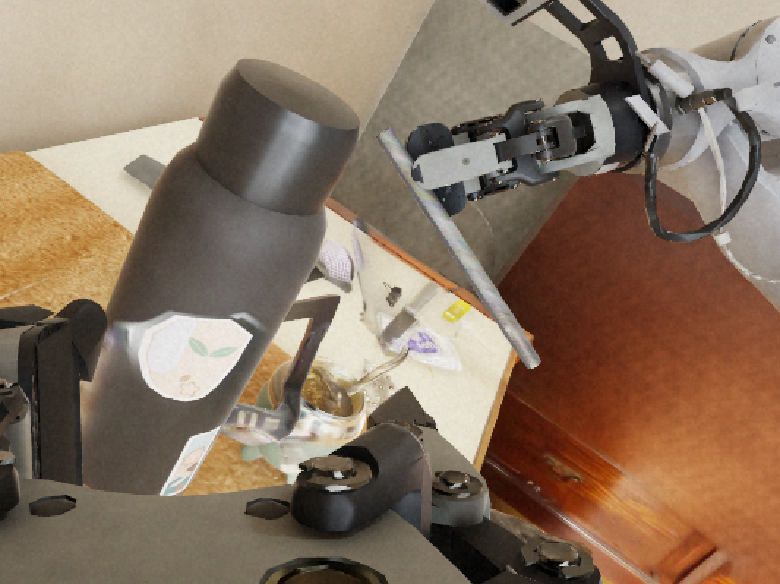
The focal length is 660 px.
How much do the fingers need to go left or right to get in line with the dark grey rod at pixel (398, 157)? Round it. Maybe 7cm to the right.
Between the black thermos flask at pixel (245, 264) and point (692, 133), which sits closer to the tool tip? The black thermos flask at pixel (245, 264) is the closer one.
What is the two-direction offset between the gripper axis and point (291, 136)? Round it. 1cm to the right and 8cm up to line up with point (291, 136).
With respect to the gripper, is point (697, 116) located on the left or on the right? Right, I think.
Need the vertical delta between the gripper's pointing axis and the dark grey rod at pixel (398, 157) in end-effector coordinates. Round it. Approximately 8cm up.
Distance from the jaw tips to the dark grey rod at pixel (398, 157) along the approach axis? Round it. About 24cm.
